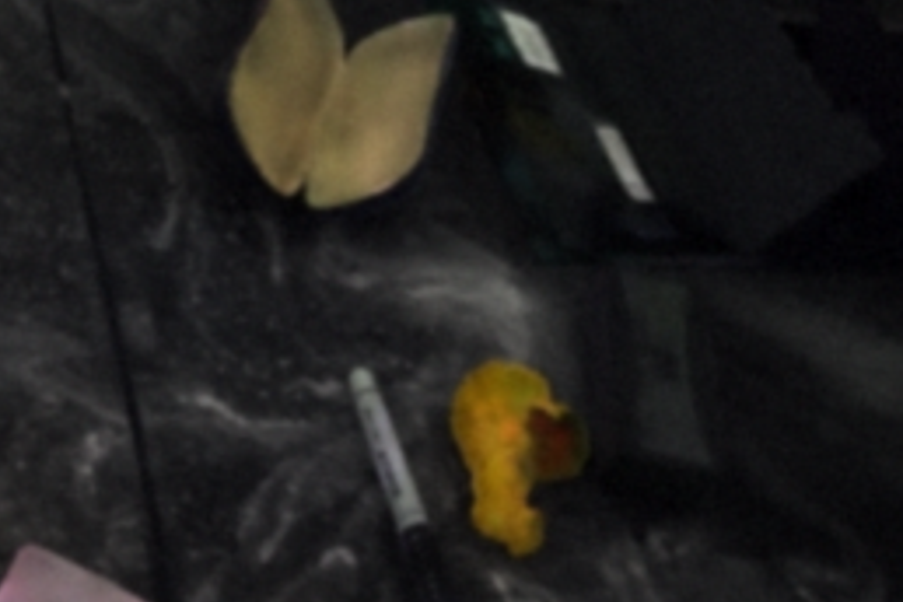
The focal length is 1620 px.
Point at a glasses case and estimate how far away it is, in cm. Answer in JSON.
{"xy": [379, 134], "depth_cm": 79.2}
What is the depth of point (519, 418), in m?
0.67
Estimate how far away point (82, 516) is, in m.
0.62
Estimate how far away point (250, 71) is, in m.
0.77
